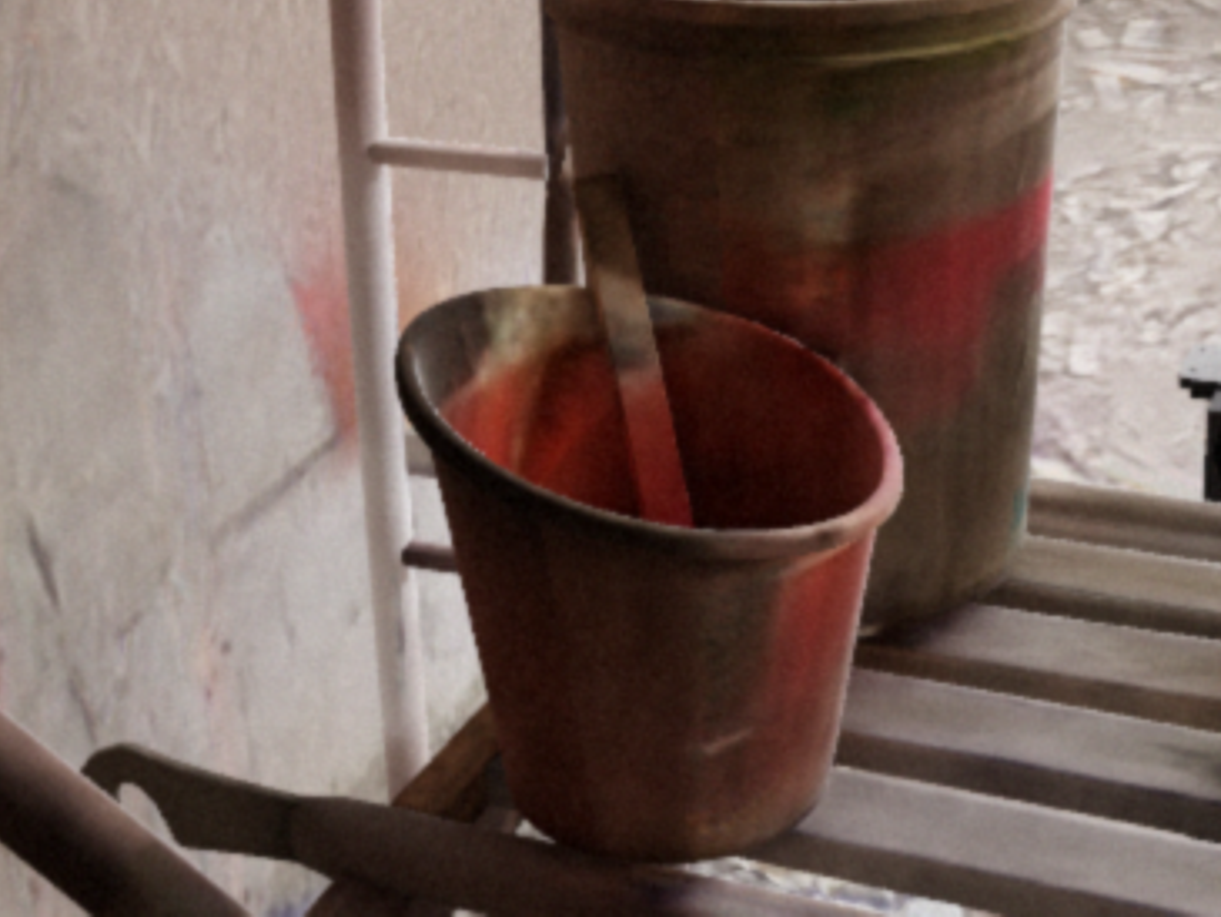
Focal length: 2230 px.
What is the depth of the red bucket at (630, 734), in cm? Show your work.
True span ≈ 21.9 cm
Edge pixels: (468, 611), (902, 488)
Apparent span = √((902 − 468)² + (611 − 488)²) = 451 px
Distance = focal length × true span / apparent span = 2230 × 21.9 / 451 = 108.3 cm
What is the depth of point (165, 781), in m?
1.213
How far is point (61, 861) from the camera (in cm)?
50.5
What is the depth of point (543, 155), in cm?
183.3
